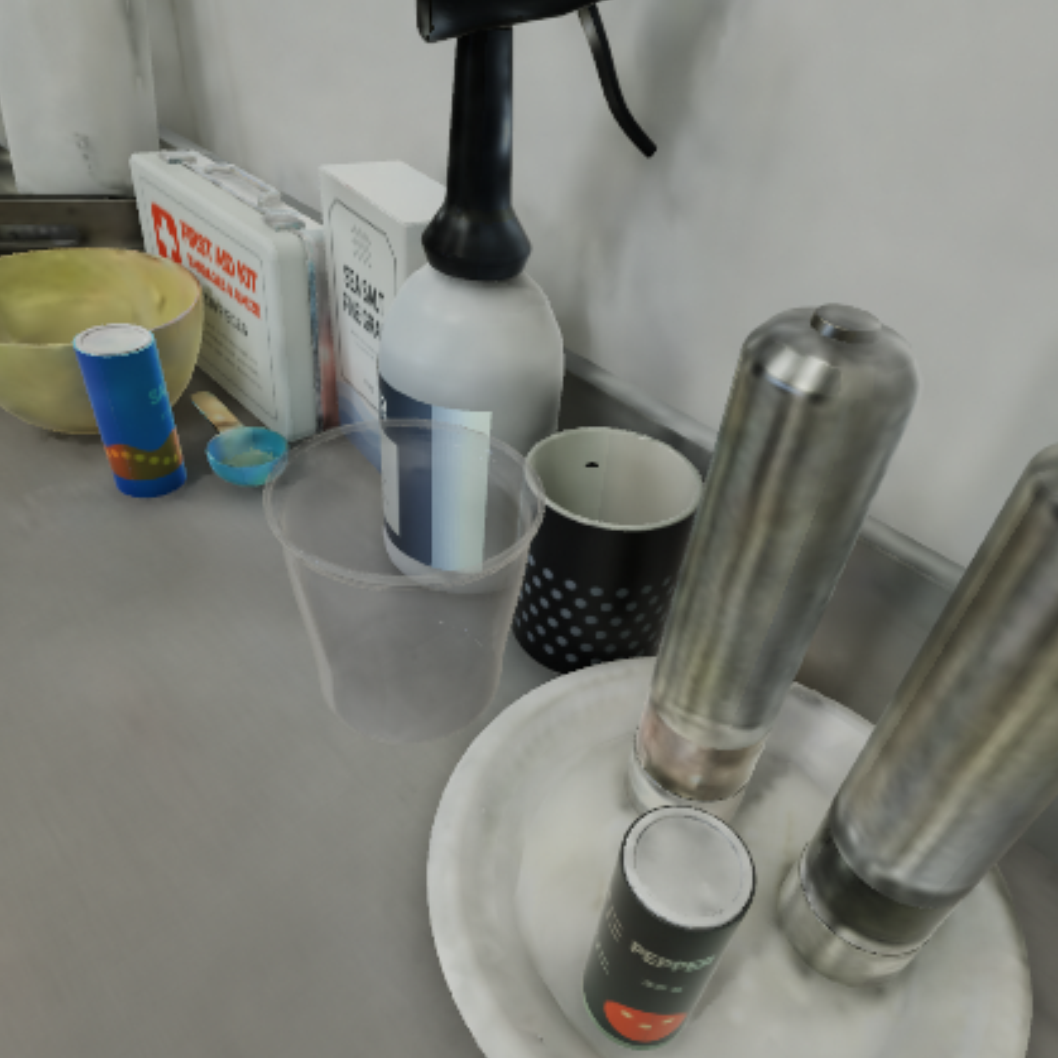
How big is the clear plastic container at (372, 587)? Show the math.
Real size ≈ 14.3 cm
Edge pixels: (378, 419), (474, 721)
Apparent size = √((474 − 378)² + (721 − 419)²) = 317 px
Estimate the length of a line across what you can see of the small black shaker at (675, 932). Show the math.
Real size ≈ 3.8 cm
Edge pixels: (603, 908), (725, 949)
Apparent size = √((725 − 603)² + (949 − 908)²) = 129 px
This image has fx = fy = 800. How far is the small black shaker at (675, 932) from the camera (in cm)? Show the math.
Distance from the camera = focal length × real size ÷ apparent size = 800 × 3.8 ÷ 129 = 23.6 cm
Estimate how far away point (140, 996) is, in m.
0.275
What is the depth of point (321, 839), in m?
0.326
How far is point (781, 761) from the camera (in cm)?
37.7
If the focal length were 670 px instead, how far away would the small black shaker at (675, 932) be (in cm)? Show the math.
Distance from the camera = focal length × real size ÷ apparent size = 670 × 3.8 ÷ 129 = 19.7 cm
